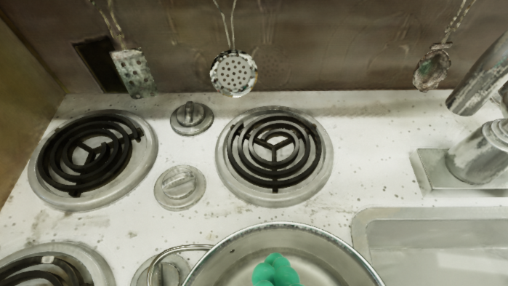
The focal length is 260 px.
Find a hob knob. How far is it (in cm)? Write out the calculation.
Position in the image: (174, 180)
Opposite edges: (161, 184), (196, 184)
Span in the image = 196 - 161 = 35 px
True span ≈ 3.5 cm
Distance = focal length * true span / span in the image = 260 * 3.5 / 35 = 26.0 cm
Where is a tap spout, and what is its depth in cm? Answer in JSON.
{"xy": [506, 52], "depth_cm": 13.1}
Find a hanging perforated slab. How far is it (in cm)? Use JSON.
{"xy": [137, 54], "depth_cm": 23.7}
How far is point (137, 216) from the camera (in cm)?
25.6
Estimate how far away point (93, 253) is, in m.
0.231
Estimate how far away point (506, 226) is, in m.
0.263
